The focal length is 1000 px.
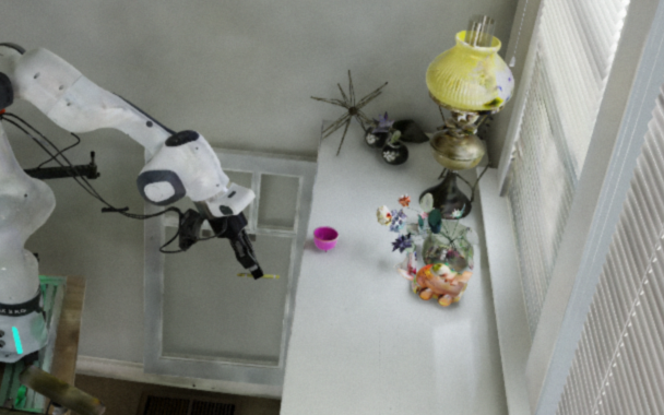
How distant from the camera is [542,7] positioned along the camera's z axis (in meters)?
2.207

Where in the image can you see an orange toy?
[448,283]

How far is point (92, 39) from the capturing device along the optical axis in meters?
2.669

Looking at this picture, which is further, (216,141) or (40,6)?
(216,141)

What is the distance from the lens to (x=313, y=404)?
186.3cm

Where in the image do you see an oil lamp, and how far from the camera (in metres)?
(471, 73), 2.205 metres

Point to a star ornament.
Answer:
[351, 110]

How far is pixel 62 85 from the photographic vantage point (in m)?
1.954

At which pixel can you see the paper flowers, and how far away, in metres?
(449, 237), 2.243 metres

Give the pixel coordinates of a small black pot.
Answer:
(398, 155)

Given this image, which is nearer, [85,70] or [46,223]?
[85,70]

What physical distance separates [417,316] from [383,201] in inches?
16.95

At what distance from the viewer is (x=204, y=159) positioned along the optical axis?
1990 millimetres

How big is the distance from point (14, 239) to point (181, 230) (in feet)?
1.196

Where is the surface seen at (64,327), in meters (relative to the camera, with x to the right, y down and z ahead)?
(-0.666, 0.298, 2.488)

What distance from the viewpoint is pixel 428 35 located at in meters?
2.613

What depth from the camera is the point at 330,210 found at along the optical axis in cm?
240.3

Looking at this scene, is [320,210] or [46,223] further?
[46,223]

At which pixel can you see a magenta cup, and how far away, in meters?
(328, 241), 2.235 meters

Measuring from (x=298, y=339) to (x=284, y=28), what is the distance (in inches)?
37.80

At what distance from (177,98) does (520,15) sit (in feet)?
3.128

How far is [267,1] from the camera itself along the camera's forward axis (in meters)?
2.583

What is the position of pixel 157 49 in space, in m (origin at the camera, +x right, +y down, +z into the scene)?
(-0.468, -0.424, 2.676)
